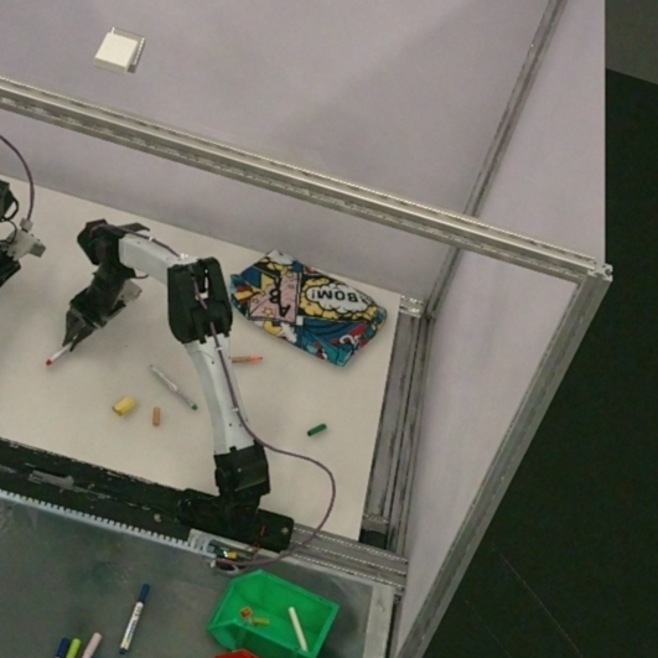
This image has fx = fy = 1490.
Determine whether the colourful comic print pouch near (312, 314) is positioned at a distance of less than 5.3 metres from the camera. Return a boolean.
true
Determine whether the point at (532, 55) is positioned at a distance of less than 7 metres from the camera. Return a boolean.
true
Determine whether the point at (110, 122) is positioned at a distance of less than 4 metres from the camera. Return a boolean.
true
